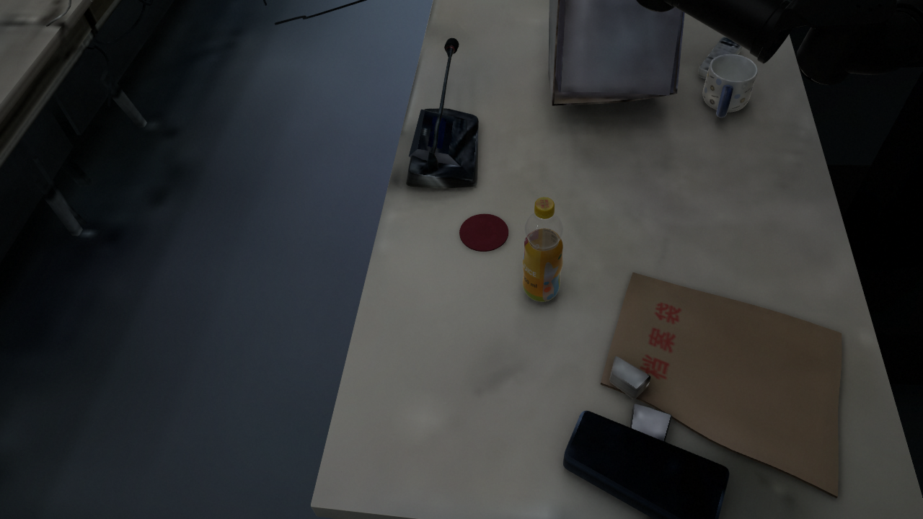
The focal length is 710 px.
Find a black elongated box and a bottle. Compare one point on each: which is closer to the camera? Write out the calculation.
Black elongated box: pixel (673, 478), depth ~ 97.0 cm
Bottle: pixel (539, 258), depth ~ 111.4 cm
Comparison: 97.0 < 111.4
Answer: black elongated box
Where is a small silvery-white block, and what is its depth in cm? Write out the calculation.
Position in the image: (626, 373)
Edge pixels: (611, 369), (645, 389)
Apparent span = sqrt((645 - 611)**2 + (389 - 369)**2) = 39 px
True span ~ 5.8 cm
Depth = focal length * true span / apparent span = 710 * 5.8 / 39 = 105.6 cm
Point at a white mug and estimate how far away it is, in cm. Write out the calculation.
Position in the image: (725, 96)
Edge pixels: (706, 79), (751, 92)
Apparent span = sqrt((751 - 706)**2 + (92 - 79)**2) = 47 px
True span ~ 9.5 cm
Depth = focal length * true span / apparent span = 710 * 9.5 / 47 = 143.5 cm
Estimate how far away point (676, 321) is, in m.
1.169
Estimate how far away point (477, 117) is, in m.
1.495
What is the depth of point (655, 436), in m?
1.030
